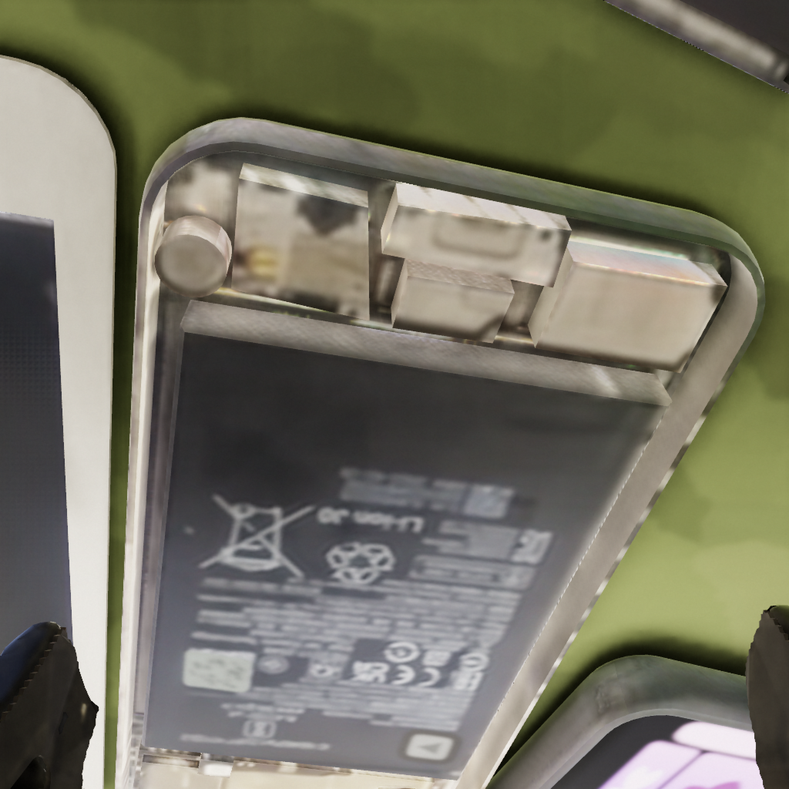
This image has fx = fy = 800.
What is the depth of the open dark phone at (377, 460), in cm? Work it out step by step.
Real size ≈ 7.5 cm
Opposite edges: (129, 450), (672, 473)
Size in the image = √((672 - 129)² + (473 - 450)²) = 543 px
Distance = focal length · real size / size in the image = 800 · 7.5 / 543 = 11.0 cm
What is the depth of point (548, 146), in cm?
9.1
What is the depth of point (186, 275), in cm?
9.1
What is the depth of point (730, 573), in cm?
13.8
